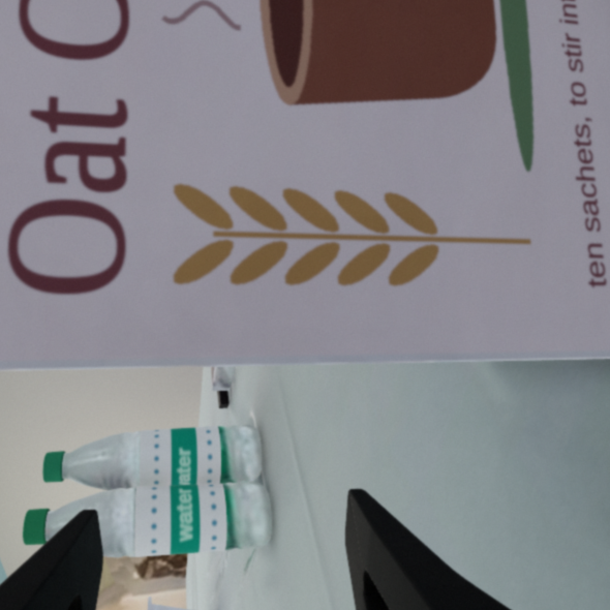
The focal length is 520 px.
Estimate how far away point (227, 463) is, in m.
0.55
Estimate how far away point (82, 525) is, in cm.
9.5
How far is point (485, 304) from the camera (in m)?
0.11
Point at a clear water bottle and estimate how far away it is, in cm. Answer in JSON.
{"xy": [134, 536], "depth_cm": 47.8}
